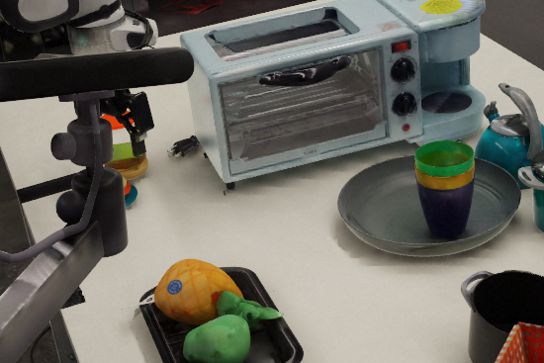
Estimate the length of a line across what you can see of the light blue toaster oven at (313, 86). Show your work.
True size: about 44.0 cm
Edges: (192, 114), (476, 51)
Apparent size = sqrt((476 - 192)^2 + (114 - 51)^2) = 291 px
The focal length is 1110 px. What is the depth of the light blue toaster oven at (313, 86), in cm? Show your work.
Depth = focal length * true size / apparent size = 1110 * 44.0 / 291 = 167.8 cm
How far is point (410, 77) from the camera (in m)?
1.652
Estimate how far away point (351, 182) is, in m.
1.593
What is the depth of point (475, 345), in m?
1.218
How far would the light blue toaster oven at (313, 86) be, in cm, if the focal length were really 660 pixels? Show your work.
Depth = focal length * true size / apparent size = 660 * 44.0 / 291 = 99.8 cm
